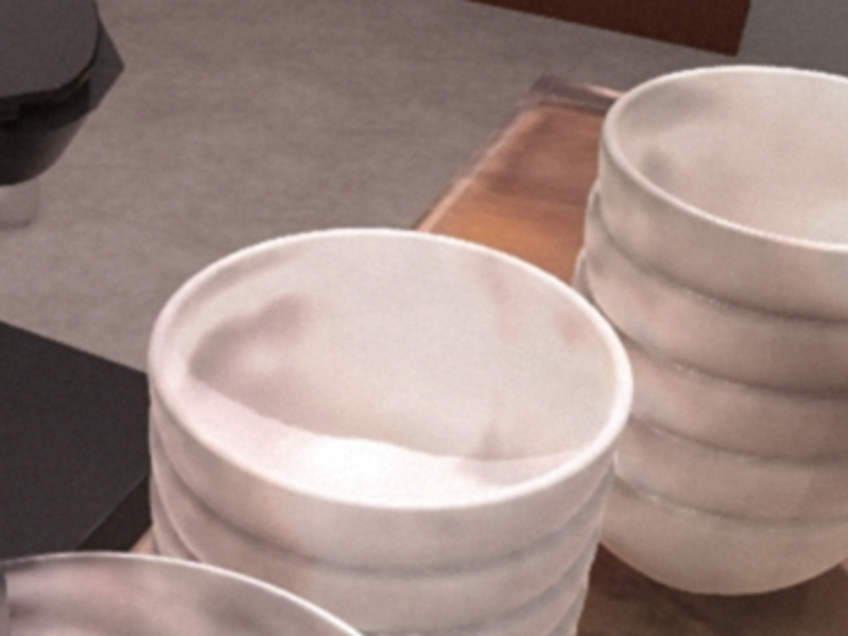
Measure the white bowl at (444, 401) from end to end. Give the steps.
Actual size ≈ 11.1 cm
Edges: (149, 384), (628, 414)
Size in pixels = √((628 - 149)² + (414 - 384)²) = 480 px
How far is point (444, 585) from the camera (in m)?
0.32
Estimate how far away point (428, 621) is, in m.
0.33
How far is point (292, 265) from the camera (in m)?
0.40
